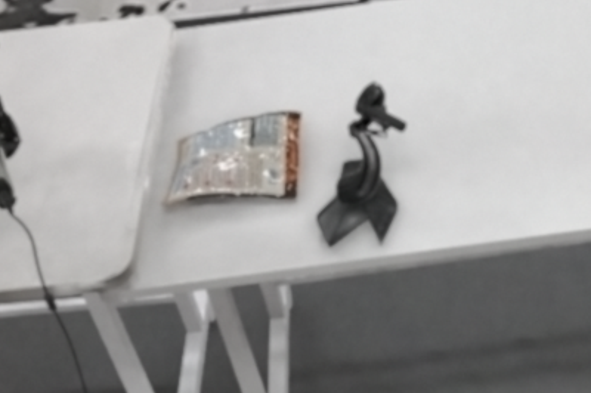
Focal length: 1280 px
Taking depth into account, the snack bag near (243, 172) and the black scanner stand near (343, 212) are 18cm apart.
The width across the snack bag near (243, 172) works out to 20cm.
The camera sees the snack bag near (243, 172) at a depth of 189cm.
